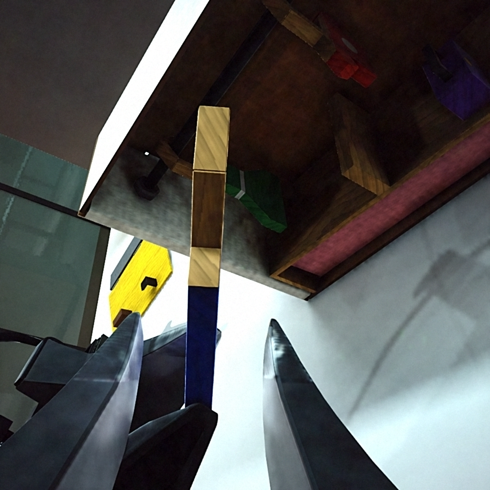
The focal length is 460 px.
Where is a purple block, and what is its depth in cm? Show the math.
Location: (461, 98)
Opposite edges: (438, 49), (475, 112)
Apparent span = √((475 - 438)² + (112 - 49)²) = 73 px
True span ≈ 3.3 cm
Distance from the camera = focal length · true span / apparent span = 460 · 3.3 / 73 = 20.8 cm
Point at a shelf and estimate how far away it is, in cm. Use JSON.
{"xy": [345, 190], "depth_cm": 26.1}
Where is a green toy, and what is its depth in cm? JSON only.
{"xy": [260, 190], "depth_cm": 27.7}
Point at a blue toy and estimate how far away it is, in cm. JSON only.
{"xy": [201, 217], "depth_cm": 10.2}
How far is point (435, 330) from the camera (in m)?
0.231
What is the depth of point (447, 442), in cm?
20.7
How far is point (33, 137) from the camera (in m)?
0.743
